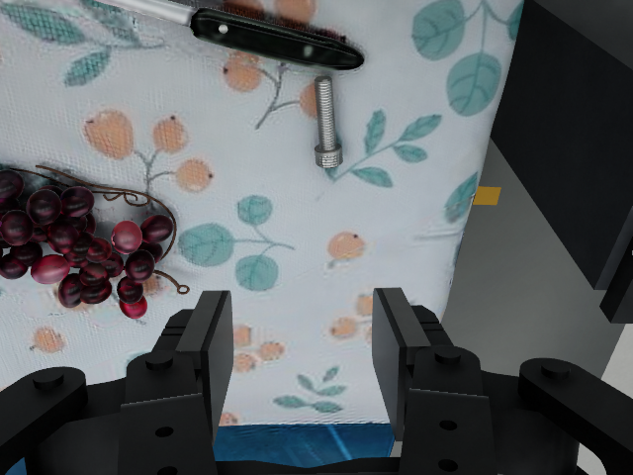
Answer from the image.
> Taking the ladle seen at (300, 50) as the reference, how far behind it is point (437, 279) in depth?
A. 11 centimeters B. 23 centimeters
A
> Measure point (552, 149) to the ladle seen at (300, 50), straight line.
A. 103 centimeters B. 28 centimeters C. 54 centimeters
B
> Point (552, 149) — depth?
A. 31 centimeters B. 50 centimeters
B
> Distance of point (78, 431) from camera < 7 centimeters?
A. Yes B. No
B
